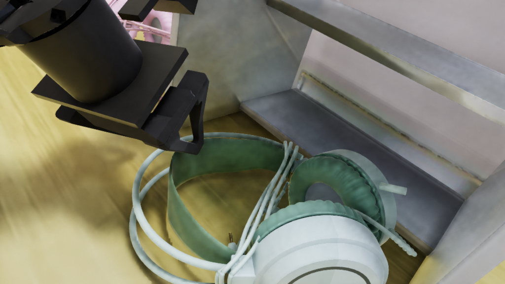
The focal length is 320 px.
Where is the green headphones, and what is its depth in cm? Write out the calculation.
Pixel: (360, 203)
Endpoints: (132, 208), (396, 208)
Apparent size = 396 - 132 = 264 px
Real size ~ 21.2 cm
Distance = focal length * real size / apparent size = 320 * 21.2 / 264 = 25.7 cm
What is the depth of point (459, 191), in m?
0.457
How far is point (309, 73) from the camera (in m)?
0.569
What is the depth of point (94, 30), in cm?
17.8
